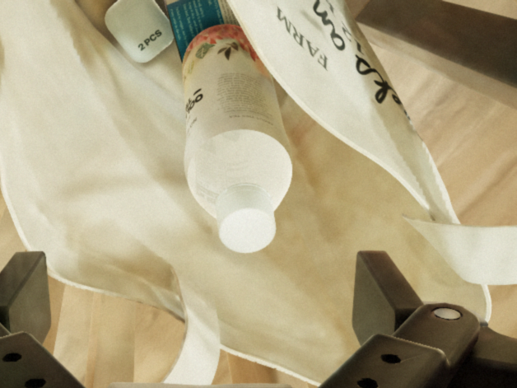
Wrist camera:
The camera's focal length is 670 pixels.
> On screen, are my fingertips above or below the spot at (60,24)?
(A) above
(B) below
(B) below
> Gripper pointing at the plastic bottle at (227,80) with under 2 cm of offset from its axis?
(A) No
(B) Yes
(A) No
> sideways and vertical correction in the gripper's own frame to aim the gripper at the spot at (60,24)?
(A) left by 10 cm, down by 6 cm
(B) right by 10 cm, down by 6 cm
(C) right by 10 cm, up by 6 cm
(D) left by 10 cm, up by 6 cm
(D) left by 10 cm, up by 6 cm
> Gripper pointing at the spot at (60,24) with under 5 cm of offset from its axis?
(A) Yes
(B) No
(B) No
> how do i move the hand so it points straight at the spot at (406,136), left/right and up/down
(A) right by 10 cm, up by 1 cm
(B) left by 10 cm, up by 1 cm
(A) right by 10 cm, up by 1 cm
